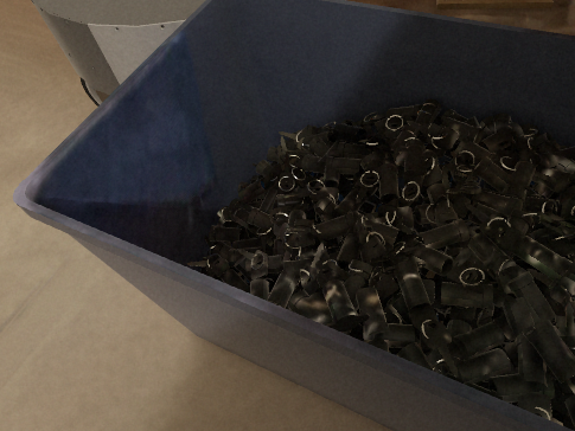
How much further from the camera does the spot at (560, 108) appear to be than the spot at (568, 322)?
Approx. 127 millimetres.

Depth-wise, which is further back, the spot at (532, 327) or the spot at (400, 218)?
The spot at (400, 218).

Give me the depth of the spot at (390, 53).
Approx. 561 millimetres.

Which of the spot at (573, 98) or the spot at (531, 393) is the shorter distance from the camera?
The spot at (531, 393).

